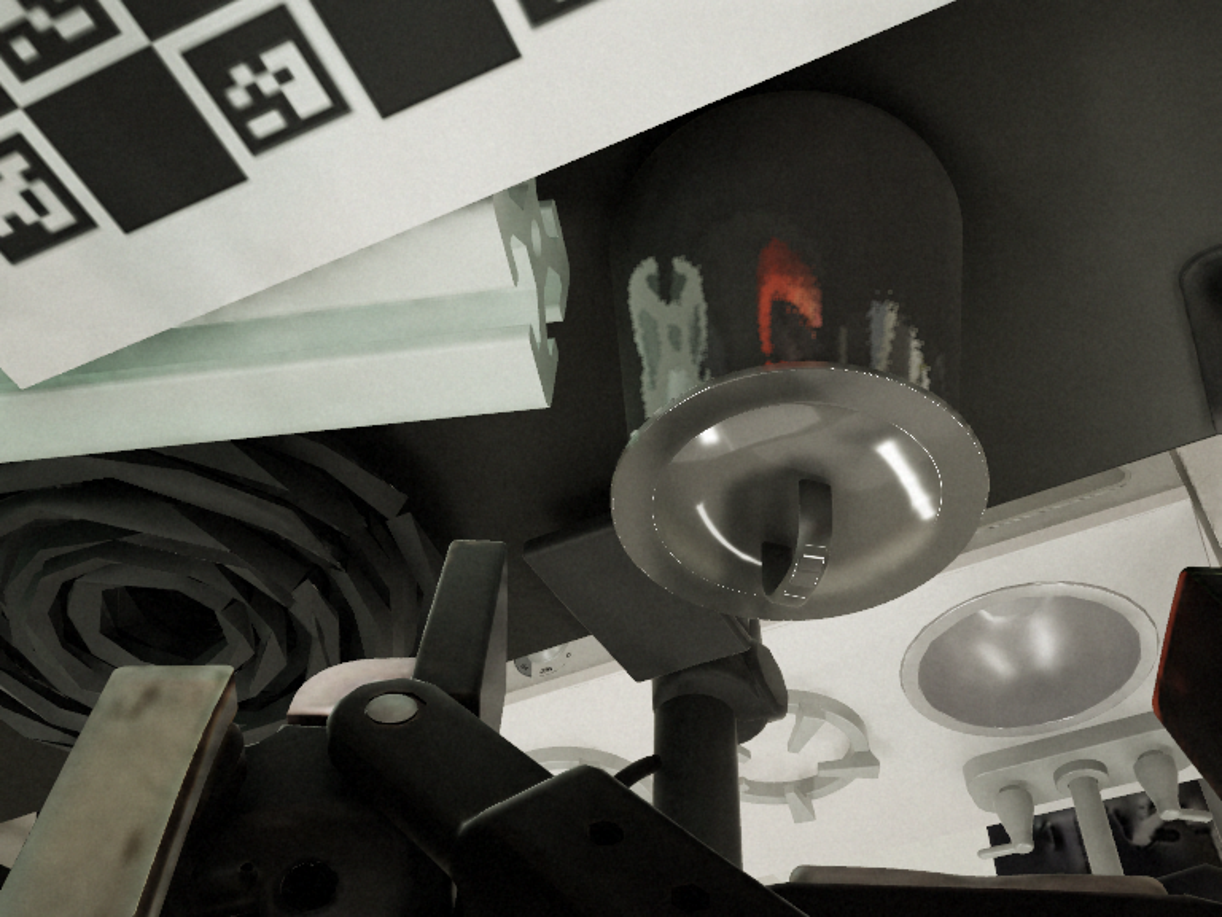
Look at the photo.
Prompt: From this photo, how wide is the small pot lid? Round it. Reply in plain English.
Response: About 5 cm, judging by the image.

Prompt: So how far away from us is the small pot lid in this picture? Round it. Reply in plain English.
Response: Maybe 17 cm.

